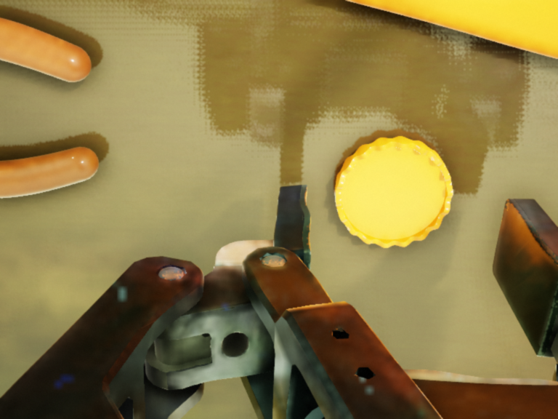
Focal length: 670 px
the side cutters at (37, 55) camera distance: 163 mm
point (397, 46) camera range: 170 mm
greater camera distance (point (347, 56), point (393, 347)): point (393, 347)
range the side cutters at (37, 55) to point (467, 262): 131 mm
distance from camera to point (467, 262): 199 mm
